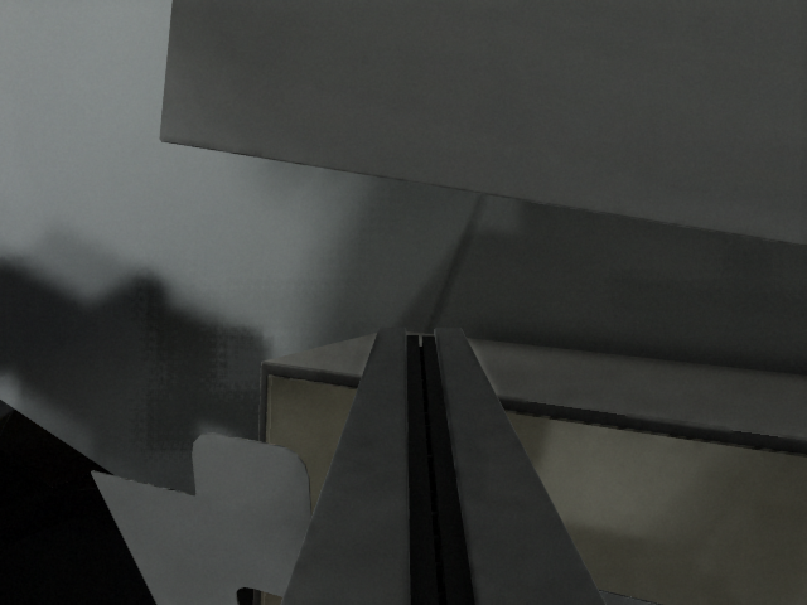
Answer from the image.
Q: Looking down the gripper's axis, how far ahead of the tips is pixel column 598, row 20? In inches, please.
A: 0.6 inches
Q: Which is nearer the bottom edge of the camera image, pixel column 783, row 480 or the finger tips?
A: Pixel column 783, row 480
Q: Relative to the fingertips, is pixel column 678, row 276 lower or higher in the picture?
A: Higher
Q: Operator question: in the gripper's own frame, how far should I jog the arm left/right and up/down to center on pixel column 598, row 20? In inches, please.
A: 1.1 inches right, 2.3 inches up
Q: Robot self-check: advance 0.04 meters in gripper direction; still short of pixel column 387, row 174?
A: No
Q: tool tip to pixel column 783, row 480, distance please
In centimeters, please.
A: 15.7 centimeters
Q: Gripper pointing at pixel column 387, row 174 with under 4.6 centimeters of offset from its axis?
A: Yes
